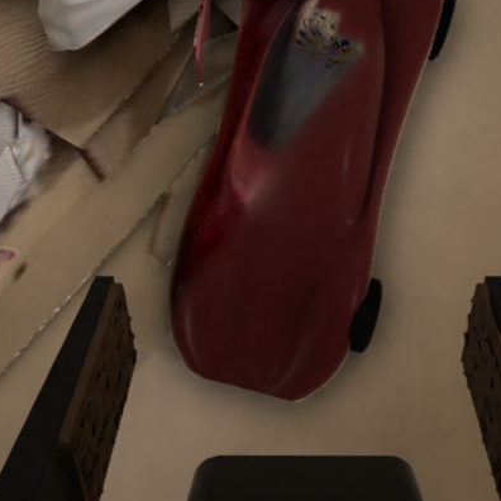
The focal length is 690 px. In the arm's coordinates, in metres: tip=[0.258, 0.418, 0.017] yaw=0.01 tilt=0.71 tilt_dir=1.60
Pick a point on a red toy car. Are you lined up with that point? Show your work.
Red toy car: at (327, 137)
Going straight down, the gripper lands at: (300, 320)
Offset right in the image ≈ 0.009 m
Offset up in the image ≈ 0.058 m
Image right, in the arm's axes = (cos(yaw), sin(yaw)) = (cos(0.01), sin(0.01)) = (1.000, 0.010)
Image up, in the arm's axes = (-sin(yaw), cos(yaw)) = (-0.010, 1.000)
Move = offset right * image right + offset up * image up = 0.009 * (1.000, 0.010) + 0.058 * (-0.010, 1.000) = (0.008, 0.058) m
Goal = tip + move = (0.258, 0.418) + (0.008, 0.058) = (0.266, 0.476) m
Length of the move = sqrt(0.008^2 + 0.058^2) = 0.059 m
Lined up (within 0.02 m)? 0.059 >= 0.02, so no
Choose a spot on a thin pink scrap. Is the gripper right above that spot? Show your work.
Thin pink scrap: at (204, 22)
Going straight down, the gripper lands at: (300, 320)
Offset right in the image ≈ -0.034 m
Offset up in the image ≈ 0.102 m
Image right, in the arm's axes = (cos(yaw), sin(yaw)) = (cos(0.01), sin(0.01)) = (1.000, 0.010)
Image up, in the arm's axes = (-sin(yaw), cos(yaw)) = (-0.010, 1.000)
Move = offset right * image right + offset up * image up = -0.034 * (1.000, 0.010) + 0.102 * (-0.010, 1.000) = (-0.035, 0.102) m
Goal = tip + move = (0.258, 0.418) + (-0.035, 0.102) = (0.223, 0.520) m
Length of the move = sqrt((-0.035)^2 + 0.102^2) = 0.108 m
Lined up (within 0.02 m)? 0.108 >= 0.02, so no
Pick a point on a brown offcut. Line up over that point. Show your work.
Brown offcut: at (118, 146)
Going straight down, the gripper lands at: (300, 320)
Offset right in the image ≈ -0.070 m
Offset up in the image ≈ 0.066 m
Image right, in the arm's axes = (cos(yaw), sin(yaw)) = (cos(0.01), sin(0.01)) = (1.000, 0.010)
Image up, in the arm's axes = (-sin(yaw), cos(yaw)) = (-0.010, 1.000)
Move = offset right * image right + offset up * image up = -0.070 * (1.000, 0.010) + 0.066 * (-0.010, 1.000) = (-0.071, 0.065) m
Goal = tip + move = (0.258, 0.418) + (-0.071, 0.065) = (0.187, 0.483) m
Length of the move = sqrt((-0.071)^2 + 0.065^2) = 0.096 m
Lined up to begin with (within 0.02 m)? 0.096 >= 0.02, so no
